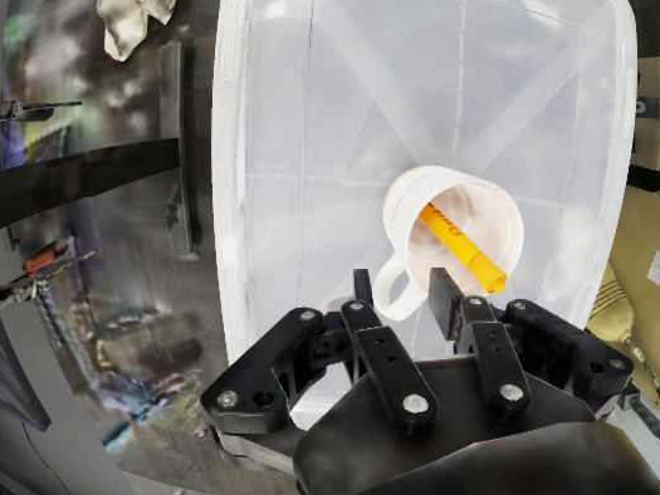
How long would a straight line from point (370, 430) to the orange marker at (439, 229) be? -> Roughly 0.200 meters
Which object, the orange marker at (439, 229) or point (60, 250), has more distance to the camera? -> Point (60, 250)
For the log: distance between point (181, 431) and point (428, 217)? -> Roughly 1.601 meters
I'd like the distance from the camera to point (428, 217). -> Roughly 0.259 meters
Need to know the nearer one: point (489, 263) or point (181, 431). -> Point (489, 263)
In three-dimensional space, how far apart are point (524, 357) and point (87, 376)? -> Roughly 1.811 meters
